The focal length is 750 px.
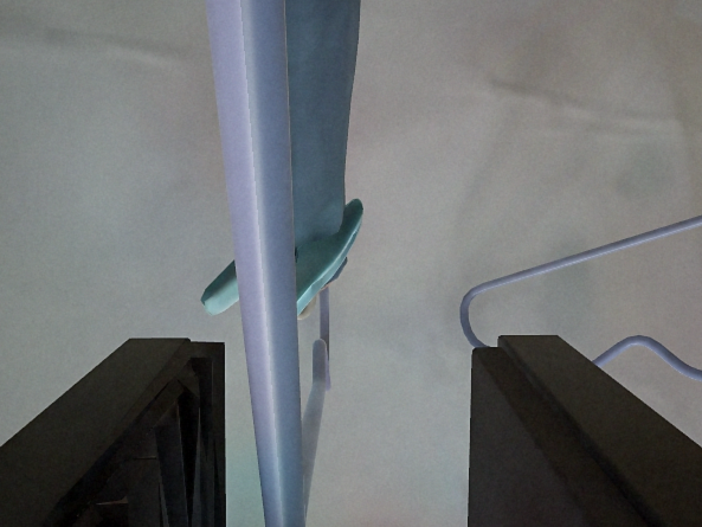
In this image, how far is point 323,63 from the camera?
0.510 feet

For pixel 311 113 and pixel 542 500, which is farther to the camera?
pixel 311 113

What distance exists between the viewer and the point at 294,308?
50mm

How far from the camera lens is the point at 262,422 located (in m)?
0.06

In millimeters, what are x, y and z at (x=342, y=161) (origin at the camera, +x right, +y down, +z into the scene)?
(-2, -27, 197)

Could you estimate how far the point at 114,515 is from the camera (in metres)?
0.04

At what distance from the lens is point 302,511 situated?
0.226 ft

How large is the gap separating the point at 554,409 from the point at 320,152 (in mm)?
135

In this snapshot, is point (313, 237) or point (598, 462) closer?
point (598, 462)

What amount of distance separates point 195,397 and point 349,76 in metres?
0.12

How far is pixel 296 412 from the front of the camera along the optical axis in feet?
0.19

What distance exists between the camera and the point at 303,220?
0.697 feet

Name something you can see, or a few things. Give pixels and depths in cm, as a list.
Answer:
- teal clothespin (322, 264): 22.4 cm

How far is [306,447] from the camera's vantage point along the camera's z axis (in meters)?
0.12

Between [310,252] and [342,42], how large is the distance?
0.08 m

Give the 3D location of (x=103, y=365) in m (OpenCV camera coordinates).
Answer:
(-0.023, 0.009, 0.069)

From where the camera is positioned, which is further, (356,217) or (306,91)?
(356,217)
